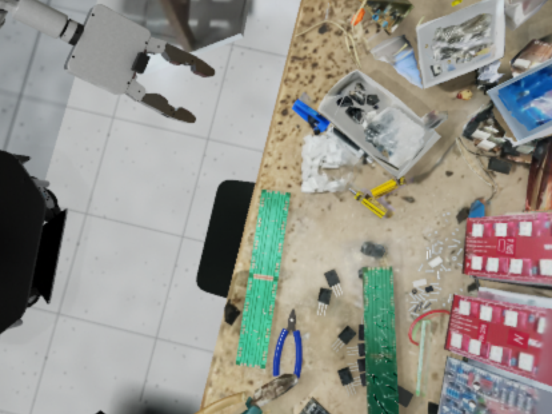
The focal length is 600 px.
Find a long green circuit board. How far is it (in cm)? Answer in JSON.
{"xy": [260, 271], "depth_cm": 103.0}
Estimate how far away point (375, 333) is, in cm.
100.7
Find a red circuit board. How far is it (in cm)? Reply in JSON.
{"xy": [482, 333], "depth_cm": 98.9}
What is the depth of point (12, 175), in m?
1.57
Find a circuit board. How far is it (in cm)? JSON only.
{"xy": [476, 402], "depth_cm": 97.6}
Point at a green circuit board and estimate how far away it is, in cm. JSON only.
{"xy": [375, 311], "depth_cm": 101.3}
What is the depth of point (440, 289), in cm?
102.6
